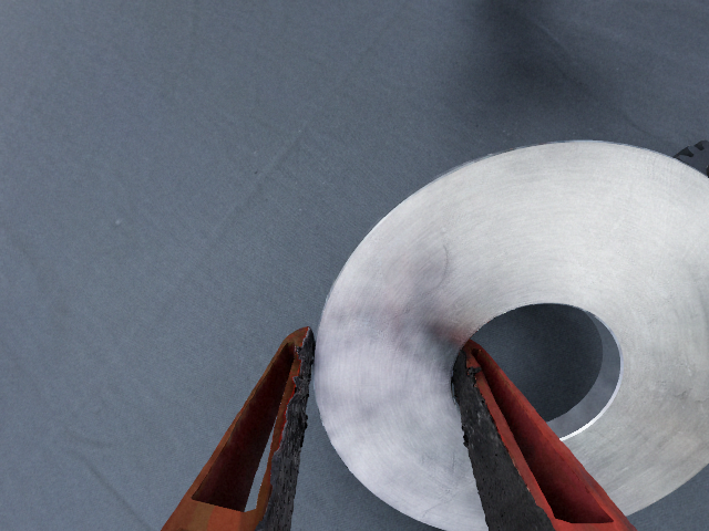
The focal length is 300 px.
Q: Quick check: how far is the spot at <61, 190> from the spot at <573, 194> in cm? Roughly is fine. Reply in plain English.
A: From the spot at <61, 190> to the spot at <573, 194> it is 36 centimetres.
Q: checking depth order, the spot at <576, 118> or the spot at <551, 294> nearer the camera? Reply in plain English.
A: Between the spot at <576, 118> and the spot at <551, 294>, the lens is nearest to the spot at <551, 294>.
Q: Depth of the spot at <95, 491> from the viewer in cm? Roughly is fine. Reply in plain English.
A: The spot at <95, 491> has a depth from the camera of 19 centimetres.
